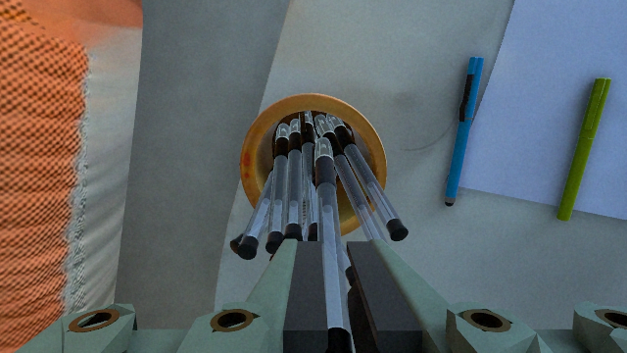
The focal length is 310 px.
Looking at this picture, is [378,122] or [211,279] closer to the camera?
[378,122]

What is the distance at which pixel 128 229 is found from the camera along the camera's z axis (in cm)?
83.8

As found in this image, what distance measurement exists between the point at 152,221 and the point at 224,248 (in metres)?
0.596

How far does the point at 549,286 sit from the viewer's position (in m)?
0.368

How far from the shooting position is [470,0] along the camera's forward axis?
0.276 m

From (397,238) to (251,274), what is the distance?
0.234 metres

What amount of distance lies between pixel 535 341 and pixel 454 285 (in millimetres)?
366

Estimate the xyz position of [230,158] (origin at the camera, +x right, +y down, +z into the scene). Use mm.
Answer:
(-209, -46, 789)

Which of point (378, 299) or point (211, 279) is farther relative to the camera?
point (211, 279)

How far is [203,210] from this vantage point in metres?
0.828

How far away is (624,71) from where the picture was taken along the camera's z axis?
295 millimetres

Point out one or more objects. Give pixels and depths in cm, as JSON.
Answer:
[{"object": "clear pen", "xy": [341, 161], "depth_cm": 21.5}, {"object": "blue pen", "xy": [458, 157], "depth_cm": 30.6}, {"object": "green pen", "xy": [578, 166], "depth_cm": 31.2}]

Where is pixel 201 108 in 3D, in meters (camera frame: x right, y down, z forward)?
(-0.270, -0.164, 0.751)

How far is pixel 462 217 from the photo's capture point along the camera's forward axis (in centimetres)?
33.8

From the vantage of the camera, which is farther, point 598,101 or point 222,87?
point 222,87

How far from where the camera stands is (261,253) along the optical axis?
0.343 metres

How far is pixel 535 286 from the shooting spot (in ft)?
1.204

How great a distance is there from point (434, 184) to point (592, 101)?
15.9 centimetres
